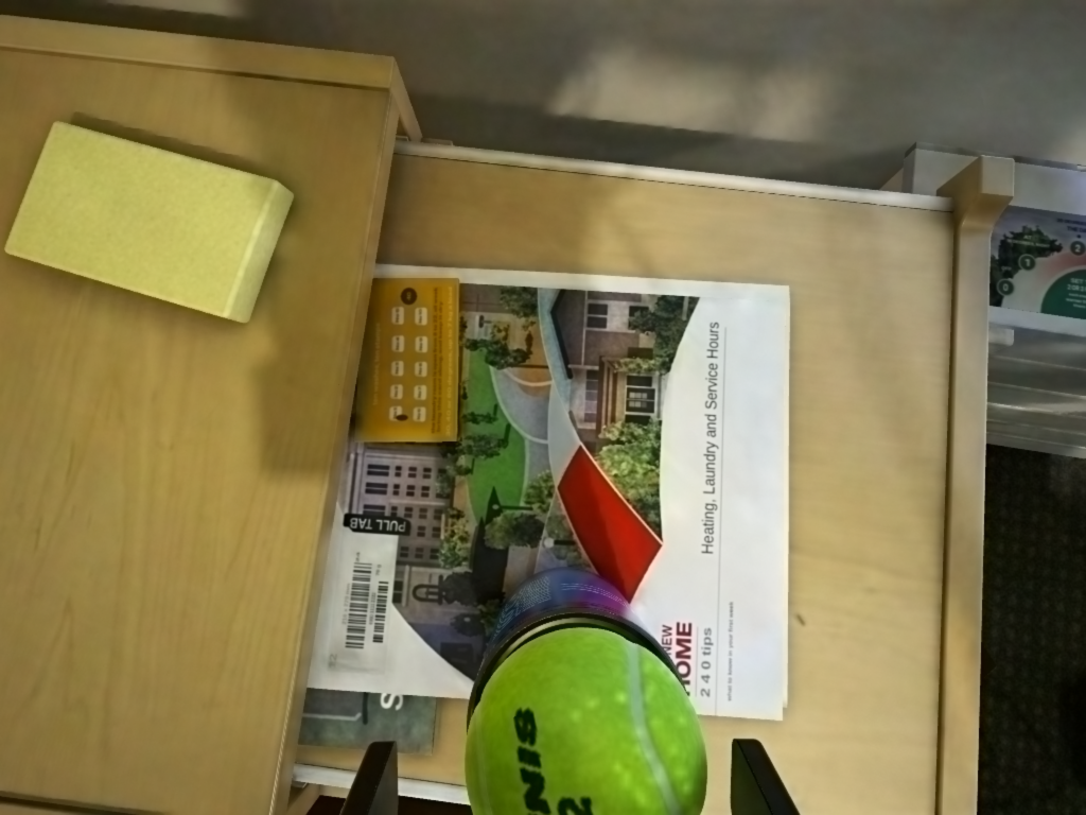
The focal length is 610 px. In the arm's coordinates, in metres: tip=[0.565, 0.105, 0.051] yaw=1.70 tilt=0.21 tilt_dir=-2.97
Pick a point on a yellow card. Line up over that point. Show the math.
Yellow card: pixel (404, 315)
Spot straight below the gripper: (559, 703)
Offset right in the image ~ -0.082 m
Offset up in the image ~ 0.164 m
Image right, in the arm's axes = (cos(yaw), sin(yaw)) = (cos(1.70), sin(1.70)) = (-0.129, 0.992)
Image up, in the arm's axes = (-sin(yaw), cos(yaw)) = (-0.992, -0.129)
Move = offset right * image right + offset up * image up = -0.082 * (-0.129, 0.992) + 0.164 * (-0.992, -0.129) = (-0.152, -0.103) m
New position = tip + move = (0.565, 0.105) + (-0.152, -0.103) = (0.413, 0.002) m
Length of the move = sqrt((-0.152)**2 + (-0.103)**2) = 0.184 m
Lined up before the move (within 0.02 m)? 0.184 >= 0.02, so no
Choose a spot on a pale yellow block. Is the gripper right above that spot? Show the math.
Pale yellow block: pixel (165, 211)
Spot straight below the gripper: (559, 703)
Offset right in the image ~ -0.184 m
Offset up in the image ~ 0.200 m
Image right, in the arm's axes = (cos(yaw), sin(yaw)) = (cos(1.70), sin(1.70)) = (-0.129, 0.992)
Image up, in the arm's axes = (-sin(yaw), cos(yaw)) = (-0.992, -0.129)
Move = offset right * image right + offset up * image up = -0.184 * (-0.129, 0.992) + 0.200 * (-0.992, -0.129) = (-0.175, -0.208) m
New position = tip + move = (0.565, 0.105) + (-0.175, -0.208) = (0.390, -0.103) m
Length of the move = sqrt((-0.175)**2 + (-0.208)**2) = 0.272 m
Lined up (within 0.02 m)? 0.272 >= 0.02, so no
